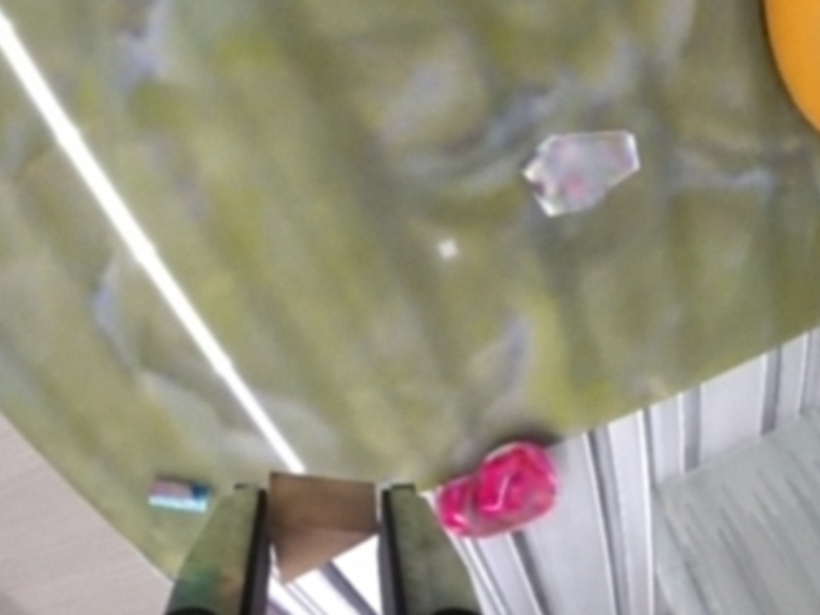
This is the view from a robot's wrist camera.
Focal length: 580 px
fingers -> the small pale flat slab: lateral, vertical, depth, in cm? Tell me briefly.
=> 5.9 cm right, 6.0 cm up and 5.3 cm forward.
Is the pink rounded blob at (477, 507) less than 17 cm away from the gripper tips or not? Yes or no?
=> yes
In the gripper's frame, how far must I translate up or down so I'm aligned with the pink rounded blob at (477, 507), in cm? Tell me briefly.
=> The gripper should go 4.9 cm down.
